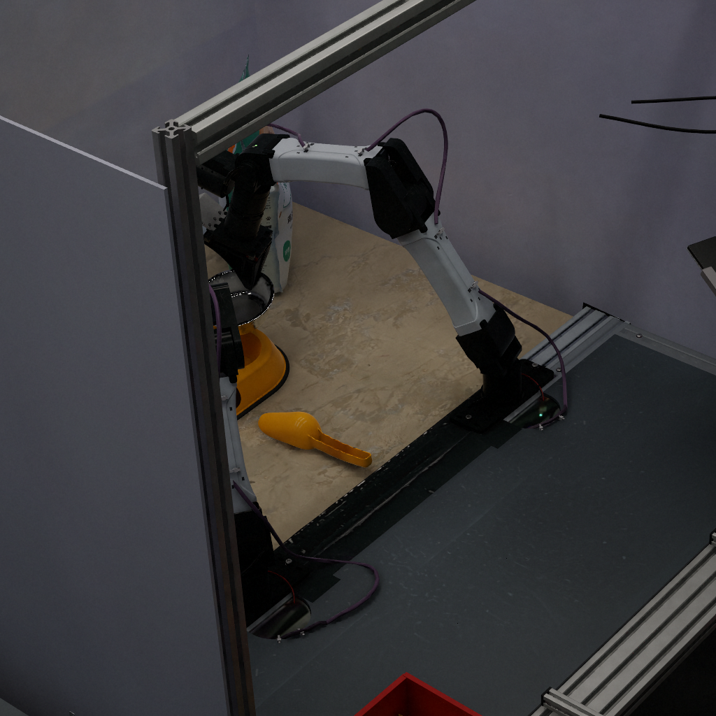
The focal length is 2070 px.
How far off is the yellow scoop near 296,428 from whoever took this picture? about 3.29 m
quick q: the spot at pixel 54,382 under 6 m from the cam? yep
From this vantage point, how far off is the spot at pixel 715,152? about 3.24 m
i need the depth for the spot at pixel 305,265 about 3.74 m
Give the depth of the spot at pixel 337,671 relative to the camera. about 2.88 m
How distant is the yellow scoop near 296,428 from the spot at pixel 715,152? about 0.79 m
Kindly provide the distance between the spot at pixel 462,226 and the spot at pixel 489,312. about 0.44 m
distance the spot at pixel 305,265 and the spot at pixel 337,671 about 1.05 m
